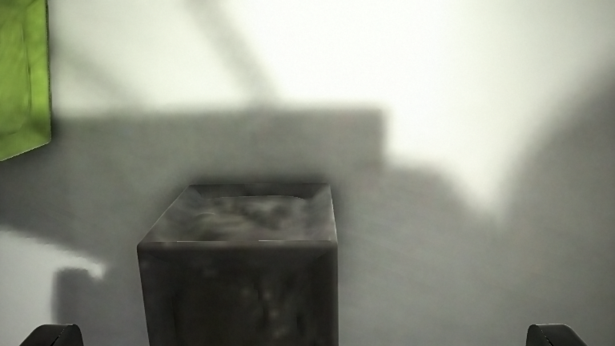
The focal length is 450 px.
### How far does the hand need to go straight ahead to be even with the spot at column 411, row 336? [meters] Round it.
0.08 m

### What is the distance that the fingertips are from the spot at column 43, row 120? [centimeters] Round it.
12 cm

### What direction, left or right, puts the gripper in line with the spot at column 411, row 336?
right

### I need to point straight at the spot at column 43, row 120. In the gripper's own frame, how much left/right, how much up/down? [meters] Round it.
left 0.09 m, up 0.03 m

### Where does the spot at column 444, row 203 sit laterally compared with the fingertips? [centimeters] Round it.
right 5 cm

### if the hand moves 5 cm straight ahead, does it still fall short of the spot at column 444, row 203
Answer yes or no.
yes

